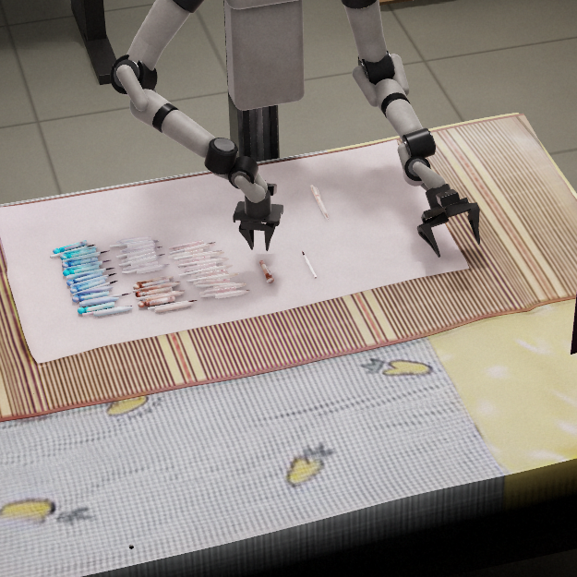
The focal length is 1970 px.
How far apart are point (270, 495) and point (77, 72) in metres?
2.573

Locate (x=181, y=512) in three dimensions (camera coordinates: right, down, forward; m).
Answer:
(-0.203, 0.426, 3.751)

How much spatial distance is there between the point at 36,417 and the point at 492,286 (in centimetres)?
102.7

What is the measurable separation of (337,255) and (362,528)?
85.0 centimetres

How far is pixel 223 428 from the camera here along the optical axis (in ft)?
12.957

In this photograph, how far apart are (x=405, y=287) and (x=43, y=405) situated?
2.746 ft

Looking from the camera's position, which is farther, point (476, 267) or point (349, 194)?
point (349, 194)

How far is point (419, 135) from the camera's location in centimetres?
433.9

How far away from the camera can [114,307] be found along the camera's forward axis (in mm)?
4277

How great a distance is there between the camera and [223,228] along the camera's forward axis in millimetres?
4518

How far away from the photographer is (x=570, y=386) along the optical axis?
400.1 cm

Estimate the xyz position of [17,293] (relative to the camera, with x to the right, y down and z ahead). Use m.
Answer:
(-0.595, 0.010, 4.330)

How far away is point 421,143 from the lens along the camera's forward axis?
14.216 ft

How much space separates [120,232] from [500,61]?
6.353 ft

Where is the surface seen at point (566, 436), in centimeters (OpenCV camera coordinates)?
(54.7, 29.1, 388.1)

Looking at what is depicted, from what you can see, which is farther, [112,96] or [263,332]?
[112,96]

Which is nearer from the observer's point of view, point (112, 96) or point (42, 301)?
point (42, 301)

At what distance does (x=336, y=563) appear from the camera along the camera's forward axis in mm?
3788

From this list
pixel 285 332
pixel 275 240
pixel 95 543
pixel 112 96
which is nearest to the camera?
pixel 95 543

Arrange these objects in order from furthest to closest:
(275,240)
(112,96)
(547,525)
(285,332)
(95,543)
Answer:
(112,96) > (275,240) > (285,332) > (547,525) > (95,543)

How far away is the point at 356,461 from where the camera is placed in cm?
386.0

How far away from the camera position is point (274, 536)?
145.36 inches

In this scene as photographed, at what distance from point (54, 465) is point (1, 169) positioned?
1.925 meters
